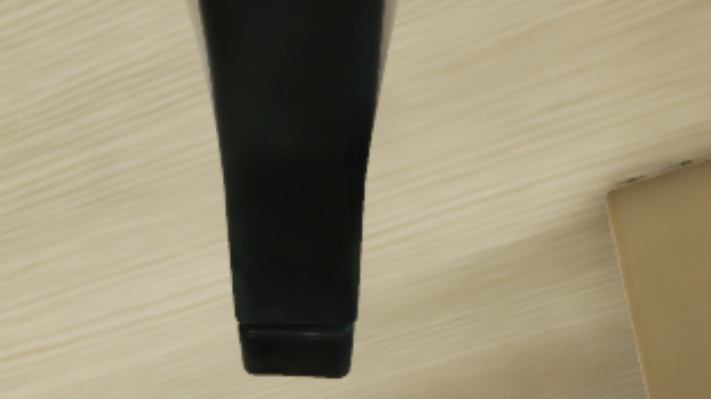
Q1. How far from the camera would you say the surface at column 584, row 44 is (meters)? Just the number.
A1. 0.48

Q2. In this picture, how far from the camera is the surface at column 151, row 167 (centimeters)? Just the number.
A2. 50

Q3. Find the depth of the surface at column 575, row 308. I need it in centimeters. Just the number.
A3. 55

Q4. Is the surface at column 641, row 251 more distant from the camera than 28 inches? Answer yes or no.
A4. No.

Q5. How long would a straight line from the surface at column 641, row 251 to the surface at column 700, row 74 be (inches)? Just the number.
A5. 2

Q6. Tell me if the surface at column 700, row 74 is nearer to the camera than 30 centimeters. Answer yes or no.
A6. No.

